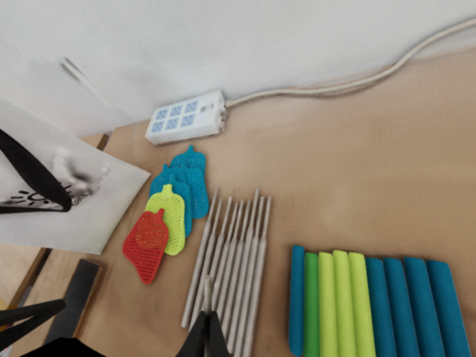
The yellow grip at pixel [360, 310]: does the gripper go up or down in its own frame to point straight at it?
Down.
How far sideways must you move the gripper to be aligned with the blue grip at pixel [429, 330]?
17.5 centimeters right.
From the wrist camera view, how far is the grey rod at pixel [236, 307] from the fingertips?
~10.4 centimeters.
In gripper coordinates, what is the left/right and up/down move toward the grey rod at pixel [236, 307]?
2.8 centimeters right; 6.7 centimeters down.
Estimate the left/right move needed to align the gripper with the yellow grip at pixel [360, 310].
13.7 centimeters right.
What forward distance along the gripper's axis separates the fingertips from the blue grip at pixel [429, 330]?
~1.7 centimeters.
